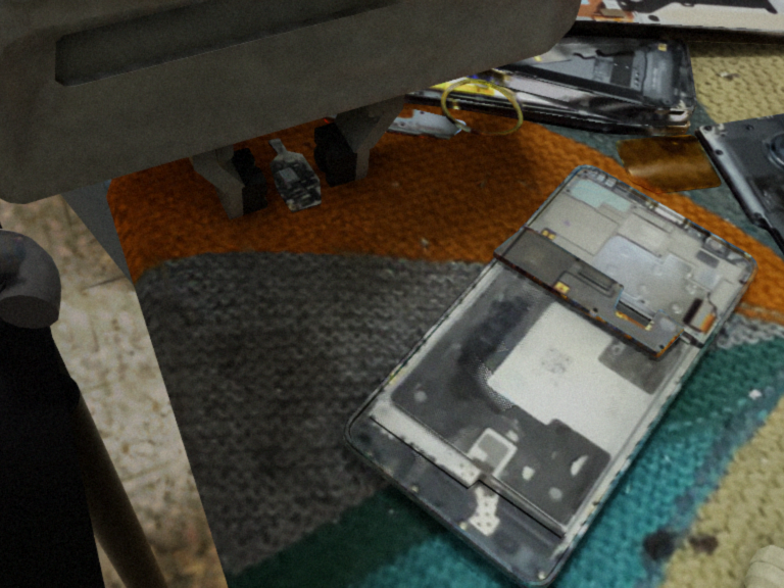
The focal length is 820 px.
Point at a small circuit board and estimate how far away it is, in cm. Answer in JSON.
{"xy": [298, 172], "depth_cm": 31.2}
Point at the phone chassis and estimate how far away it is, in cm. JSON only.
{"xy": [469, 409], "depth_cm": 25.7}
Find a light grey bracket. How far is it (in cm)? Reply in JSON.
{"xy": [418, 123], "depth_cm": 33.1}
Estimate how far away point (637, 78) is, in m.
0.343
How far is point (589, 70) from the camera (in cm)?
34.3
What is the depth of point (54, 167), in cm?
23.0
